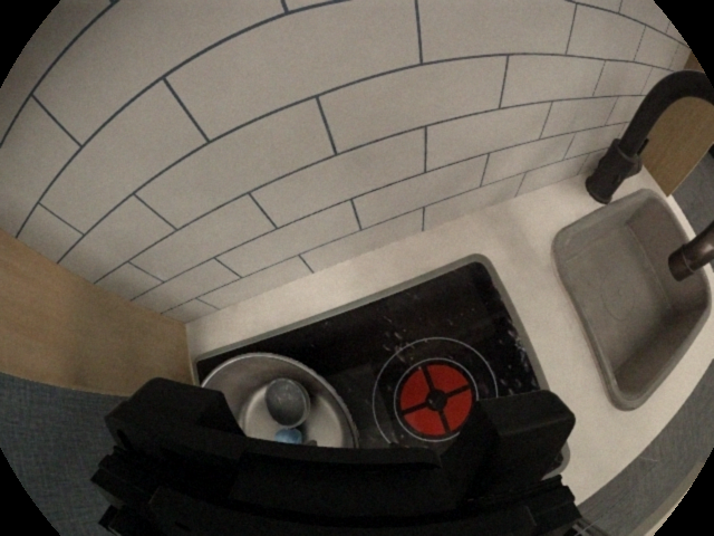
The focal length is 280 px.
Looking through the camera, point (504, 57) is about 0.10 metres away.
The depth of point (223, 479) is 0.03 metres.
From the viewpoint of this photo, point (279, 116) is 0.10 metres away.
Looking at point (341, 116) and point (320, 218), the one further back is point (320, 218).
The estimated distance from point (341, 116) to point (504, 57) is 0.09 metres.
